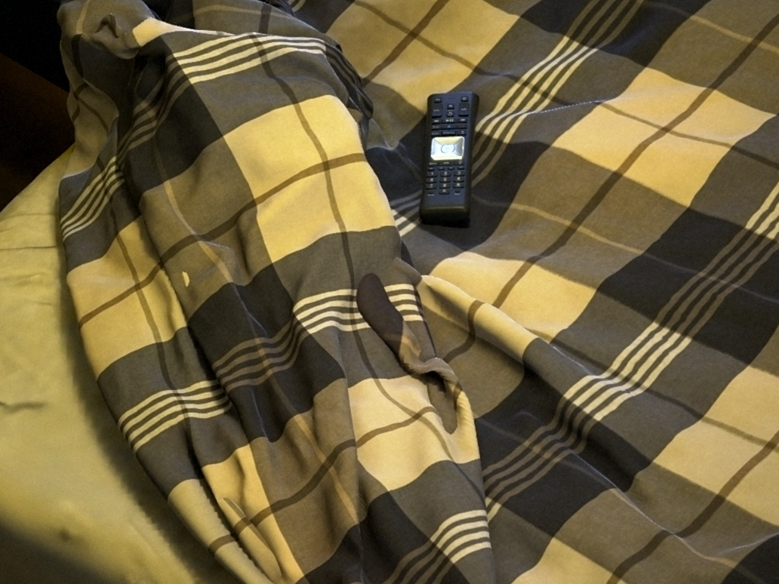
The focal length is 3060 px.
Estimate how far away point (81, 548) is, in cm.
273.6
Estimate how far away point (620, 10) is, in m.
3.11
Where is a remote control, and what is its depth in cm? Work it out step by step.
Location: (450, 112)
Opposite edges: (425, 155), (472, 159)
Size in the image = sqrt((472 - 425)^2 + (159 - 155)^2) = 47 px
Physical size ≈ 4.7 cm
Distance from the camera = focal length * physical size / size in the image = 3060 * 4.7 / 47 = 306.0 cm
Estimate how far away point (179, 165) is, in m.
2.87
